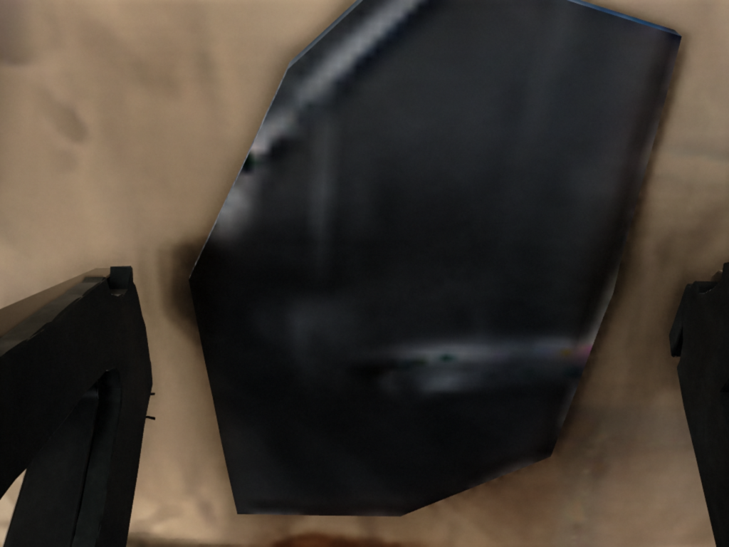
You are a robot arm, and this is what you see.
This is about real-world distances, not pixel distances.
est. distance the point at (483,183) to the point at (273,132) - 2.4 centimeters
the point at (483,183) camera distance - 8.8 centimeters
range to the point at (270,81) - 8.6 centimeters
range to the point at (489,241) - 9.3 centimeters
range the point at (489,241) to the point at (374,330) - 1.8 centimeters
